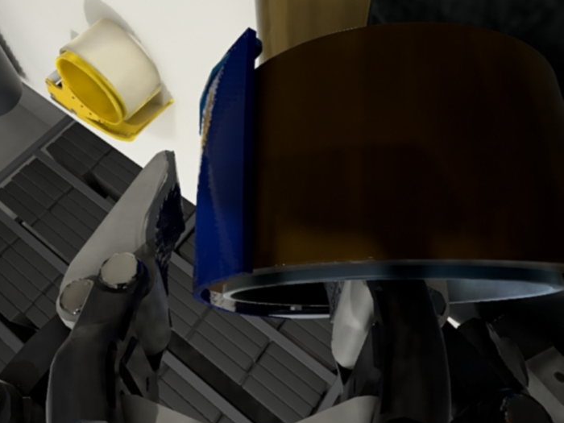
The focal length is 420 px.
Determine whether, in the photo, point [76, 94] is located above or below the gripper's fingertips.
Above
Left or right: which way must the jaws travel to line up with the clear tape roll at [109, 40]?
Left
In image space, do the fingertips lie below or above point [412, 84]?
Below
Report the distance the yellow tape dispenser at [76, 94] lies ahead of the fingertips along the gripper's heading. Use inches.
9.4 in
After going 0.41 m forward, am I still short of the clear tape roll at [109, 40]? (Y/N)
N
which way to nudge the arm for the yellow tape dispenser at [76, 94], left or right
Left
